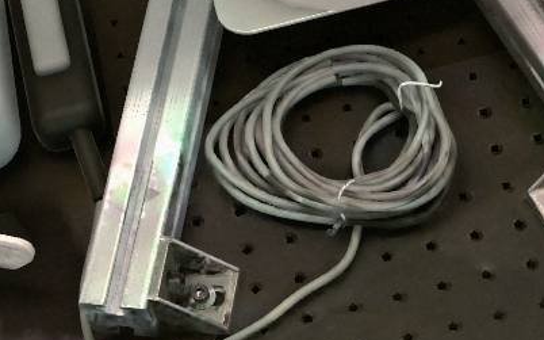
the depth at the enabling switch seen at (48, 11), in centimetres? Roughly 101.1 centimetres
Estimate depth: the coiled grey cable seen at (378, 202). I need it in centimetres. Roughly 91.6 centimetres
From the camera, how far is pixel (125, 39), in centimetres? Roughly 103.0 centimetres
